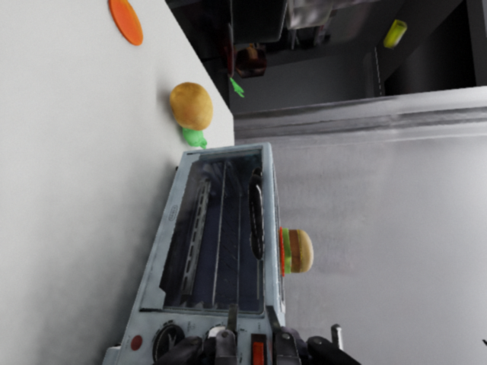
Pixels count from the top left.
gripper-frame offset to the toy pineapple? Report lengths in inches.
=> 4.1 left / 10.8 up / 6.9 forward
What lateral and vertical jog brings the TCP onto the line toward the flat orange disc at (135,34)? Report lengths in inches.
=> 7.0 left / 14.2 up
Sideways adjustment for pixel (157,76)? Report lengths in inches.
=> 6.6 left
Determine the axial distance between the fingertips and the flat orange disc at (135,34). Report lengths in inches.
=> 3.8
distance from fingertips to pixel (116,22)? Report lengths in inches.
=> 15.7
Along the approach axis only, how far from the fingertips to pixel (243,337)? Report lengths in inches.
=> 1.3
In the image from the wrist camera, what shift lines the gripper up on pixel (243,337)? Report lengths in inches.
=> 0.3 left / 1.4 down
